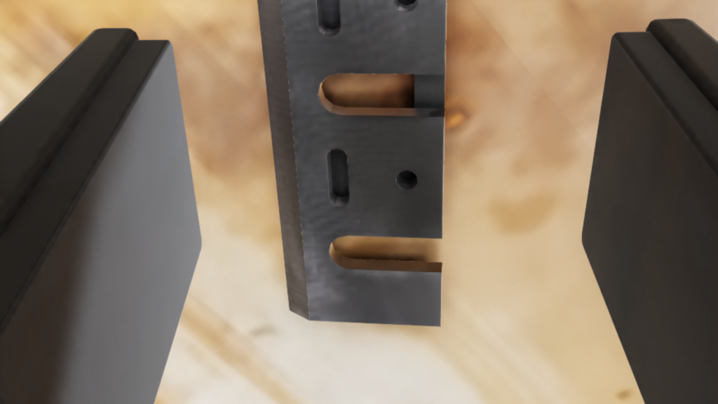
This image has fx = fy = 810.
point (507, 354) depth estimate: 14.8 cm
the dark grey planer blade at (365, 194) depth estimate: 12.4 cm
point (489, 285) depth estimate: 14.0 cm
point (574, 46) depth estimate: 11.8 cm
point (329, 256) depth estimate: 13.1 cm
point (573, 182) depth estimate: 13.0 cm
